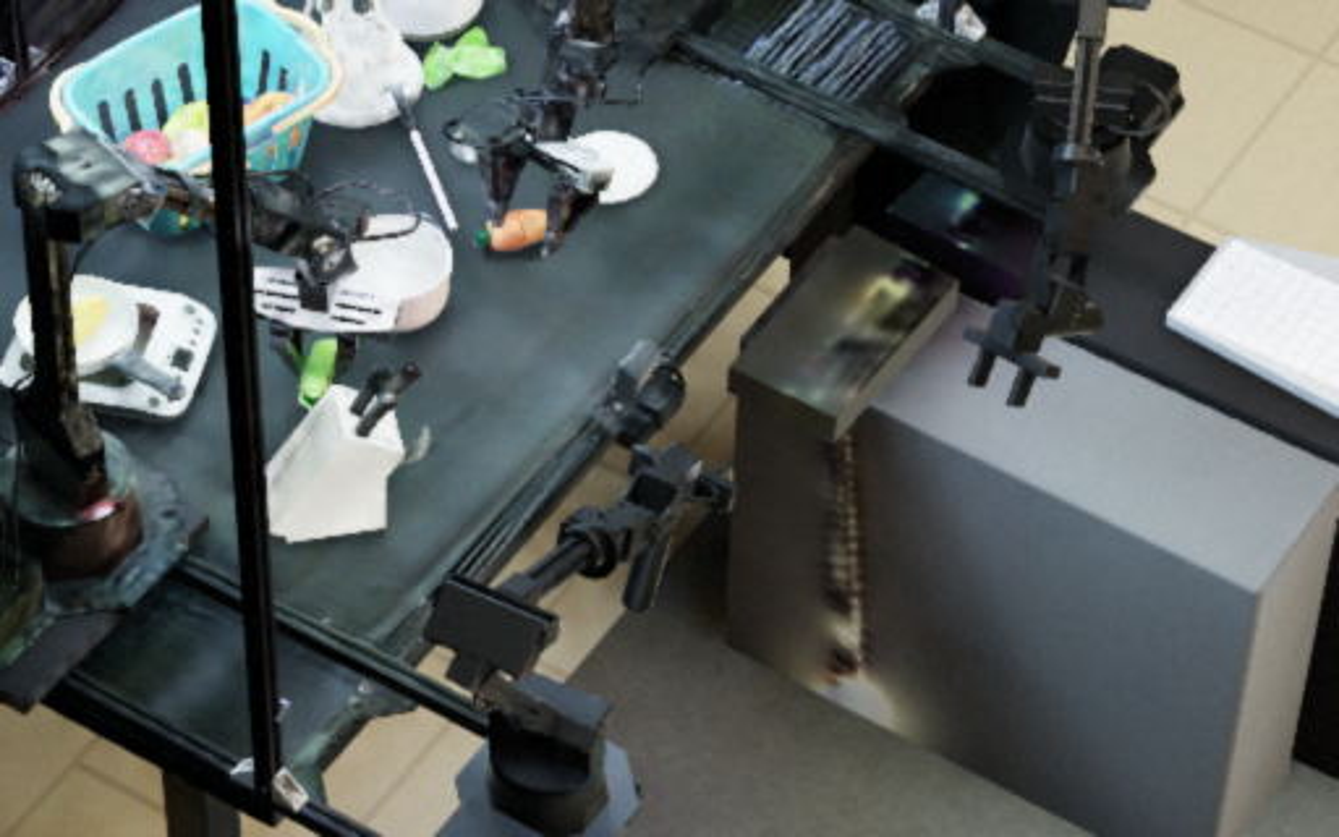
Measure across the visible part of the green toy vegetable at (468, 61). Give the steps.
Physical span ≈ 6.5 cm
Edge pixels: (442, 61), (504, 61)
Apparent span = 504 - 442 = 62 px
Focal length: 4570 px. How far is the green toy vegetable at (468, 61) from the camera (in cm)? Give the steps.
Depth = focal length · physical span / apparent span = 4570 · 6.5 / 62 = 479.1 cm
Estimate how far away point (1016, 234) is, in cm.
489.1
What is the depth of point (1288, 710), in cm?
490.2
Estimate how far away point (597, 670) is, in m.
5.122
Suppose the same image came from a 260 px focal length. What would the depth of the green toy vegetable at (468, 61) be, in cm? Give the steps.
Depth = focal length · physical span / apparent span = 260 · 6.5 / 62 = 27.3 cm
